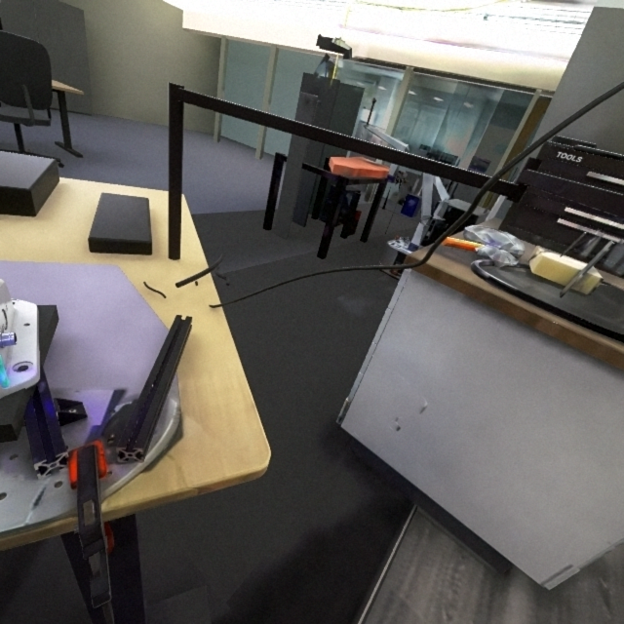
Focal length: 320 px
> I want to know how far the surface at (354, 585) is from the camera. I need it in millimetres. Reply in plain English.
From the lens, the surface at (354, 585) is about 951 mm away.
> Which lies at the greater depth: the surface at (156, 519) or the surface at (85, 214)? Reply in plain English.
Of the surface at (156, 519) and the surface at (85, 214), the one with the larger depth is the surface at (156, 519).
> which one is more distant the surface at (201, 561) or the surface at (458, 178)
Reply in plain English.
From the camera's viewpoint, the farther of the surface at (201, 561) and the surface at (458, 178) is the surface at (201, 561).
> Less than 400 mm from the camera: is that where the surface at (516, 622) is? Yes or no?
No
